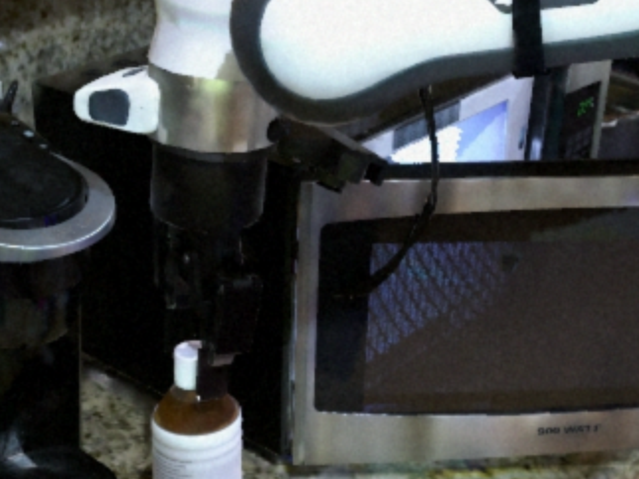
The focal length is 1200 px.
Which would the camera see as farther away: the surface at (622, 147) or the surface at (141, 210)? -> The surface at (622, 147) is further.
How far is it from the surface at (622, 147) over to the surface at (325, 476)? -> Straight line: 0.601 m.
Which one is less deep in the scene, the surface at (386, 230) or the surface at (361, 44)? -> The surface at (361, 44) is in front.
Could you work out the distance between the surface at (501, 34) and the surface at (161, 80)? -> The distance is about 0.225 m.
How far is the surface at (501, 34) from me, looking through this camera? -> Around 0.607 m.
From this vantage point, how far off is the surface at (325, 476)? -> The surface at (325, 476) sits about 1.052 m away.
